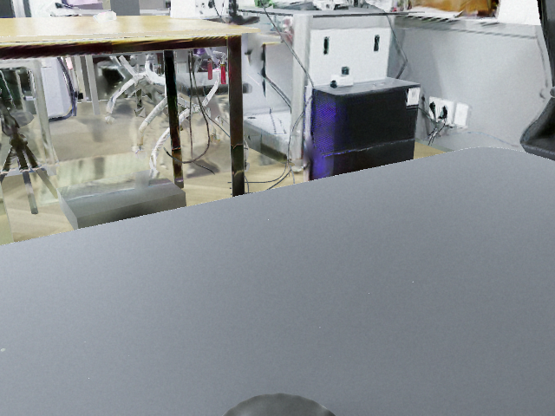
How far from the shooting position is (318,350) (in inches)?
10.04

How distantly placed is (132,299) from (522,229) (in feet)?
0.971

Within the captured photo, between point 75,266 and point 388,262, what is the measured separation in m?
0.212

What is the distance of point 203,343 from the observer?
10.19 inches

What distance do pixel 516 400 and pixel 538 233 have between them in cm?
19.2

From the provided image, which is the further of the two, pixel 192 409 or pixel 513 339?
pixel 513 339

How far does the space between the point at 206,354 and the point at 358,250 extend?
145 millimetres

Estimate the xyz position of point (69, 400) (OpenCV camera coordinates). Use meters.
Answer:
(-0.094, 0.087, 0.222)

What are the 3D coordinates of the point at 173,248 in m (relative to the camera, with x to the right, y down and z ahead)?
(-0.075, 0.029, 0.353)

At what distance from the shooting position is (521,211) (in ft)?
1.375

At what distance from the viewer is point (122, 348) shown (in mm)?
254

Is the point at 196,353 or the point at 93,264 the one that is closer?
the point at 196,353

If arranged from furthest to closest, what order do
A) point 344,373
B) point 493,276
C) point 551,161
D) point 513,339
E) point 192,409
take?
1. point 551,161
2. point 493,276
3. point 513,339
4. point 344,373
5. point 192,409

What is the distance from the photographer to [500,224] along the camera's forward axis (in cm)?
39.4

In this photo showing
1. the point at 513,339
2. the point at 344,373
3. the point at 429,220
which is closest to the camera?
the point at 344,373

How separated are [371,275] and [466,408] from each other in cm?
11.4

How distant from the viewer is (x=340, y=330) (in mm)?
270

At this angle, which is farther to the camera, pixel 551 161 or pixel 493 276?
pixel 551 161

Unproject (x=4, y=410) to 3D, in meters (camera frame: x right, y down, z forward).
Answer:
(-0.121, 0.090, 0.216)

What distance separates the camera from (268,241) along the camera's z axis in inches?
14.35

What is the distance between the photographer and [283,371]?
9.48 inches

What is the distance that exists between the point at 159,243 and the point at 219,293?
82mm

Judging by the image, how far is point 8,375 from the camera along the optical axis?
0.236m
